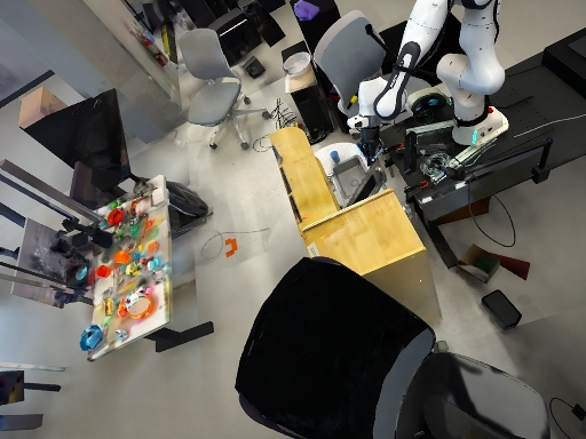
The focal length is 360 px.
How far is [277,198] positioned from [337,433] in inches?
81.03

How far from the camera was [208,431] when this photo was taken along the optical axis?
223.7cm

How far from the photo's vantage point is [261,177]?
306.8cm

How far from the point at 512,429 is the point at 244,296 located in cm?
174.5

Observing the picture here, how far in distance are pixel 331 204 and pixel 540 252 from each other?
4.334 feet

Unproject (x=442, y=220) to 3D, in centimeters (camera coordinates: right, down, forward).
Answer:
(91.4, 0.4, 221.0)

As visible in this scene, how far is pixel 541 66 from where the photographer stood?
1.708 metres

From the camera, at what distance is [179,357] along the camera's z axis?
2570 mm

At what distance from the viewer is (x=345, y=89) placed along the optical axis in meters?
2.240

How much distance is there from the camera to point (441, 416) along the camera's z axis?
124.8 cm

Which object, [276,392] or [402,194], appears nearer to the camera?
[276,392]

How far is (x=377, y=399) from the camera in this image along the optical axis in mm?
1142

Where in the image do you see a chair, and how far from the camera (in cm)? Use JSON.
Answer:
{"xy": [218, 103], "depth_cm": 309.7}

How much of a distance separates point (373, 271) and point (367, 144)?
54.2cm

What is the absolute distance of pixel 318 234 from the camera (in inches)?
55.09

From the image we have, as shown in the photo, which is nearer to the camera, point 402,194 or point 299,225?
point 299,225

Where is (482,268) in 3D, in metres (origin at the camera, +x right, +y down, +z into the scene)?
(1.008, 0.259, 1.921)

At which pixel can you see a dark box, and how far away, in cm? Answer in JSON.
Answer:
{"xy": [501, 305], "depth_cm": 184.7}

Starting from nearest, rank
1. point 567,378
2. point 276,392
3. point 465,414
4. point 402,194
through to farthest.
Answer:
point 276,392 → point 465,414 → point 567,378 → point 402,194
